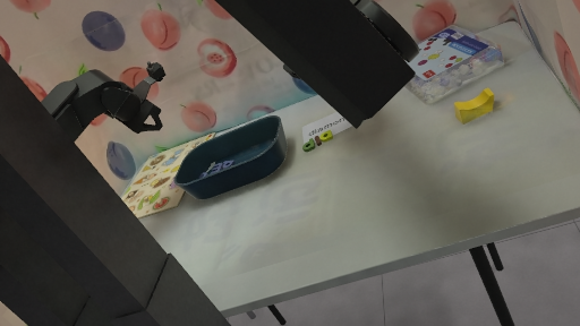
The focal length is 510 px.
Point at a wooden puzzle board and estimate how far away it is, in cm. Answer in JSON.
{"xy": [164, 170], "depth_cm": 127.2}
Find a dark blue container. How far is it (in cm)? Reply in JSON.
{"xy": [266, 143], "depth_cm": 111.0}
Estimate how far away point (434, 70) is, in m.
0.944
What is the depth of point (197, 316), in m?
0.540
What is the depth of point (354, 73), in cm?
49.8
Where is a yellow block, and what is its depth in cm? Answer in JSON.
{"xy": [462, 112], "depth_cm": 82.6}
